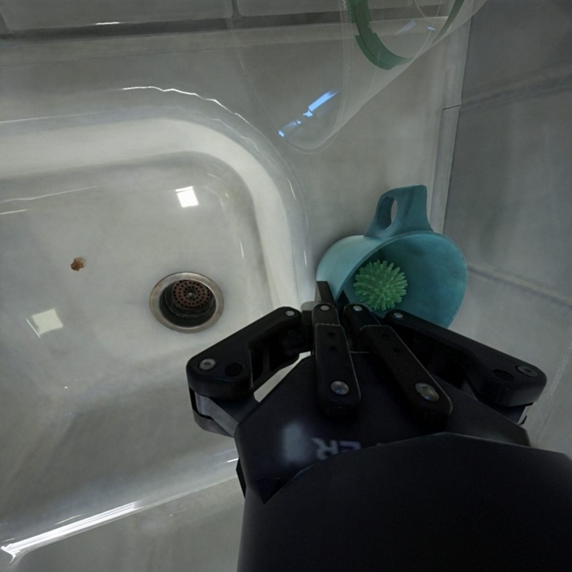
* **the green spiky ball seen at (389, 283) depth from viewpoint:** 189 millimetres
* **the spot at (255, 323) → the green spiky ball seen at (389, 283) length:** 122 millimetres
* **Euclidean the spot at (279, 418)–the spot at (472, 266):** 199 millimetres
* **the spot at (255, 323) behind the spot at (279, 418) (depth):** 41 millimetres
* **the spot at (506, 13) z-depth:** 137 millimetres
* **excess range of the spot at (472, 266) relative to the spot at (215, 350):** 100 millimetres
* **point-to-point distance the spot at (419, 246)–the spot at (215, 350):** 149 millimetres
